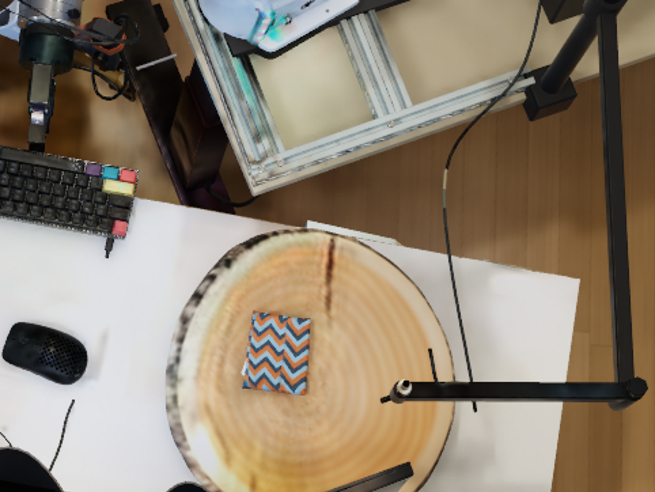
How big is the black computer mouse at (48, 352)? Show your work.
Real size ≈ 11.4 cm
Opposite edges: (7, 336), (86, 368)
Size in pixels = sqrt((86 - 7)^2 + (368 - 336)^2) = 85 px
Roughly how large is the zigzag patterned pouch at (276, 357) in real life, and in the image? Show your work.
Real size ≈ 10.0 cm
Opposite edges: (272, 391), (282, 315)
Size in pixels = sqrt((282 - 272)^2 + (391 - 315)^2) = 77 px
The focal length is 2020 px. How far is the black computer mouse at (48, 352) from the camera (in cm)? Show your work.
Distance = focal length * real size / size in pixels = 2020 * 11.4 / 85 = 270.9 cm
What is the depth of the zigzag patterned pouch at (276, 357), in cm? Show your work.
Distance = focal length * real size / size in pixels = 2020 * 10.0 / 77 = 262.3 cm
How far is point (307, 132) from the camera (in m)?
2.779
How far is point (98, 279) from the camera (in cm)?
272.9
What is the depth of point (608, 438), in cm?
347.8
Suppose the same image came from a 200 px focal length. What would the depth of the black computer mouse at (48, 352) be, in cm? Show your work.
Distance = focal length * real size / size in pixels = 200 * 11.4 / 85 = 26.8 cm
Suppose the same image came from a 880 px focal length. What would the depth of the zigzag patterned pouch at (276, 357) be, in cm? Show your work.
Distance = focal length * real size / size in pixels = 880 * 10.0 / 77 = 114.3 cm
